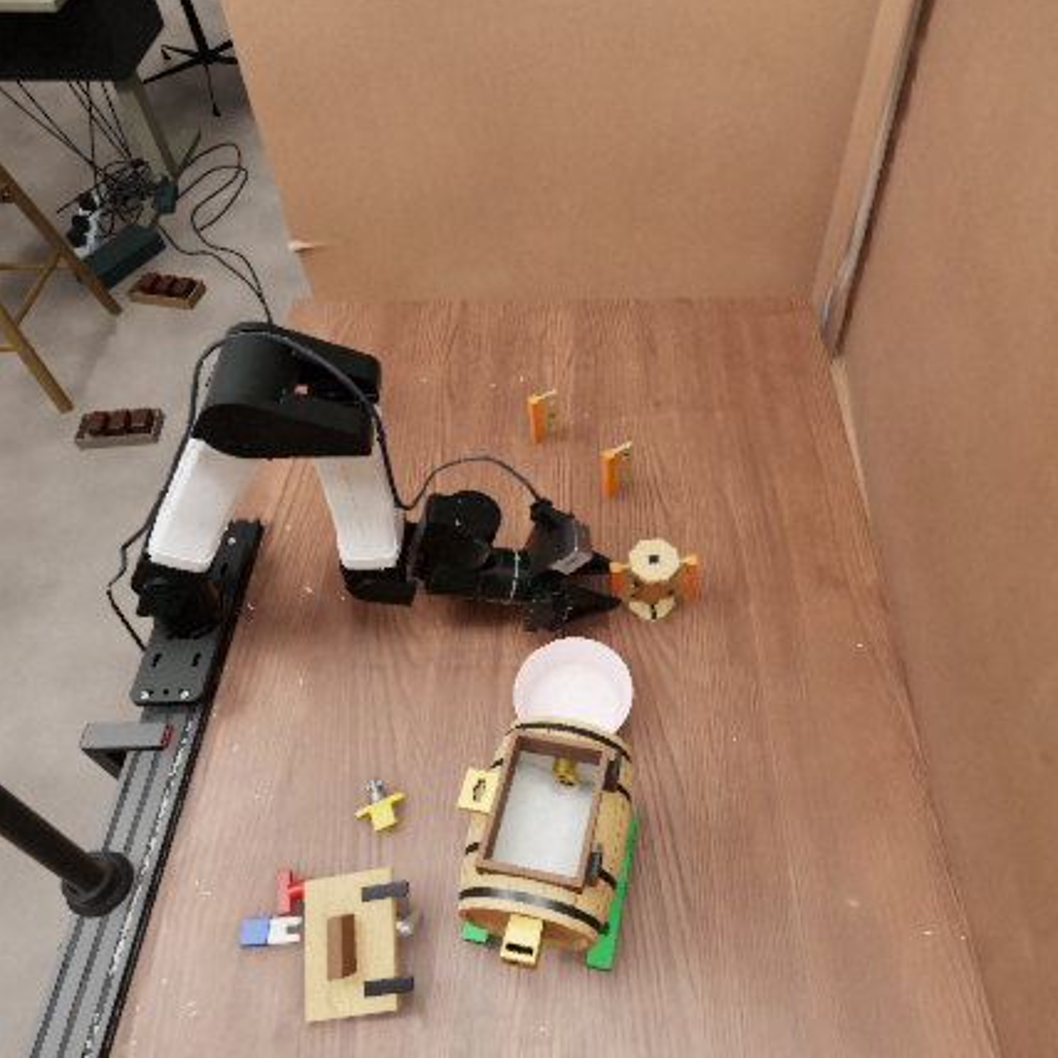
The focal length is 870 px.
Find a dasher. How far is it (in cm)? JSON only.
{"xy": [655, 576], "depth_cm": 92.0}
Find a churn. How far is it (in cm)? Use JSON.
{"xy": [526, 851], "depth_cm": 75.8}
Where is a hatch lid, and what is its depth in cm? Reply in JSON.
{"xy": [345, 965], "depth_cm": 71.9}
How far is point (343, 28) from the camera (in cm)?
101.4
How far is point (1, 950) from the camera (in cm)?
141.8
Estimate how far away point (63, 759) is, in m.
1.619
